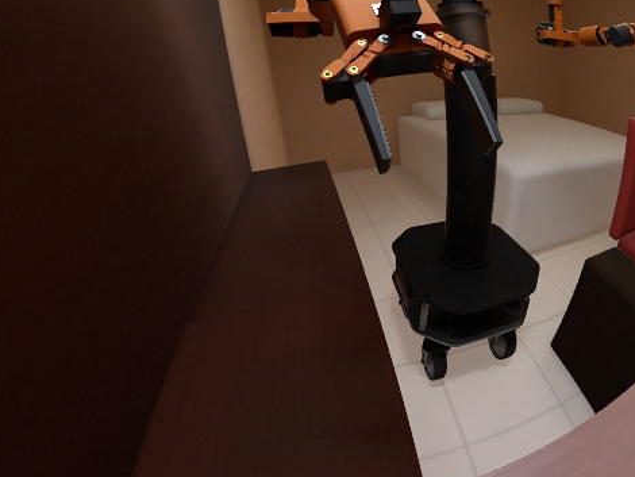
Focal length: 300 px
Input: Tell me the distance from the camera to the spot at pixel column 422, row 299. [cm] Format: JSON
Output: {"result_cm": 83.2}
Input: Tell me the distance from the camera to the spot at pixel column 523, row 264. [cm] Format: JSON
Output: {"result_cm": 86.0}
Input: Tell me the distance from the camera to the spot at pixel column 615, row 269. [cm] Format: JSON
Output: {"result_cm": 66.0}
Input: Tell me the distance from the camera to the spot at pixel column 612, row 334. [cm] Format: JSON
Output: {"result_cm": 61.5}
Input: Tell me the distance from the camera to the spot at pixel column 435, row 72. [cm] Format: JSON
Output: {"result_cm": 21.2}
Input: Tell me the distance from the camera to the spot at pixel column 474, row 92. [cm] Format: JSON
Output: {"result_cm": 18.1}
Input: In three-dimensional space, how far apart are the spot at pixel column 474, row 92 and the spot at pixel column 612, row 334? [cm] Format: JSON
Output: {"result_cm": 102.7}
